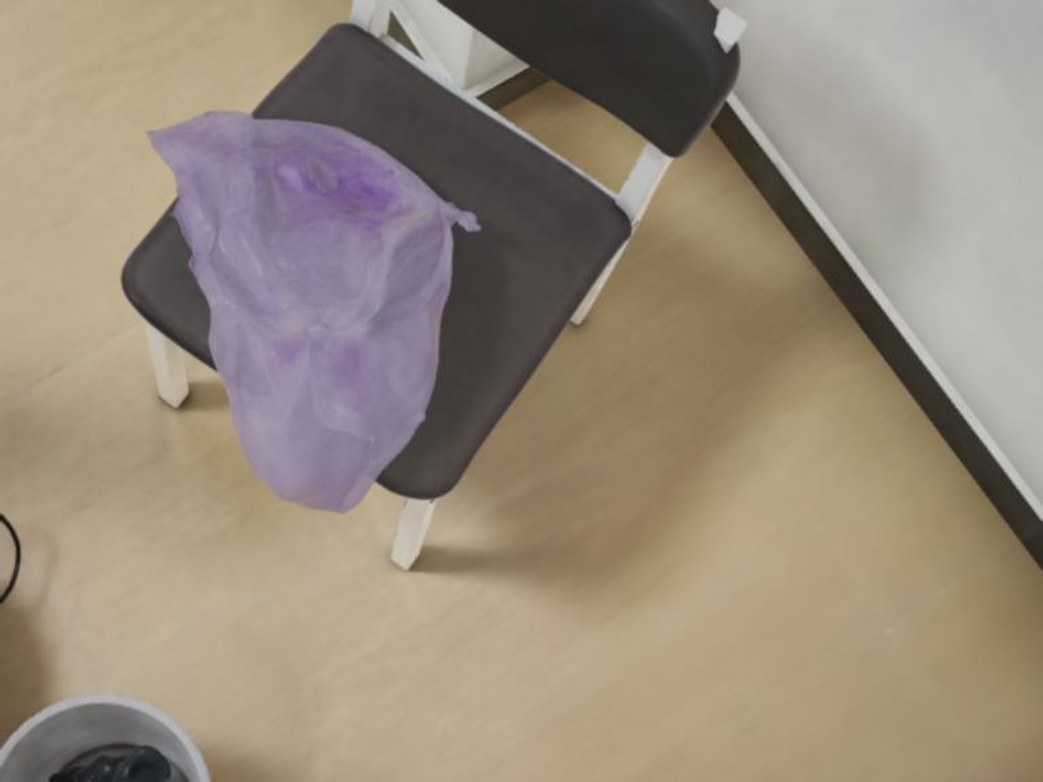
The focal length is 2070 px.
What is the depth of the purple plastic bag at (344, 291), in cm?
197.2
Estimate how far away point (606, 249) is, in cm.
209.5
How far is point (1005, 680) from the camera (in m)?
2.462
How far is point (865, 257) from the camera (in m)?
2.458
